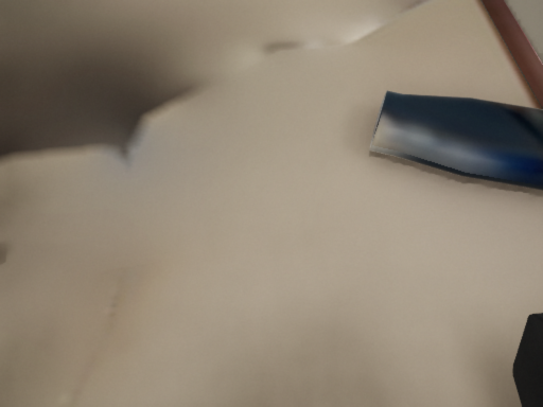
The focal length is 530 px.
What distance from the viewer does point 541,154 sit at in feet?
0.470

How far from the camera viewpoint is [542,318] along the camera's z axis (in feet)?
0.278

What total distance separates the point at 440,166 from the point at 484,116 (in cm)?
1.9

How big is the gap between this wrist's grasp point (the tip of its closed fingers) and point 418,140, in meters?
0.084

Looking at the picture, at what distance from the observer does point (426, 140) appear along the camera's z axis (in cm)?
14.7

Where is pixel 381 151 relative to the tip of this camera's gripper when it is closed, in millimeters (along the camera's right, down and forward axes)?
(38, -39, 61)

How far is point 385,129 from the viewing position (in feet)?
0.488

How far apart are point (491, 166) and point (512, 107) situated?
23mm

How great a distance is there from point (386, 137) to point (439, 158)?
0.051 feet

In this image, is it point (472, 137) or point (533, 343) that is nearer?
point (533, 343)

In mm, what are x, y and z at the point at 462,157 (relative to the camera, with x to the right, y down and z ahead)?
(52, -13, 145)

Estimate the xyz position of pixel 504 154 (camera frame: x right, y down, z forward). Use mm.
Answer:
(63, -13, 144)

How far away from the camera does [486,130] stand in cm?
14.7

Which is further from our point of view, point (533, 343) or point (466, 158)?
point (466, 158)

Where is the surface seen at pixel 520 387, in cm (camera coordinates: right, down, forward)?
(4.3, 3.2, 9.2)

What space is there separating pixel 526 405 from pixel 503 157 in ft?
0.243

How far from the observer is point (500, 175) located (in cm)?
14.5

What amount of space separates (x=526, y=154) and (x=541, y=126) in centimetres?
1.2

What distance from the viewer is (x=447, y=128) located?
14.8 centimetres

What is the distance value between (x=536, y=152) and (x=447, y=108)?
26 mm

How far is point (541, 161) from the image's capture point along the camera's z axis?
14.3 centimetres

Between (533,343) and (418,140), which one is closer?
(533,343)

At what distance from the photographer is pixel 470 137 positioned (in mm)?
146
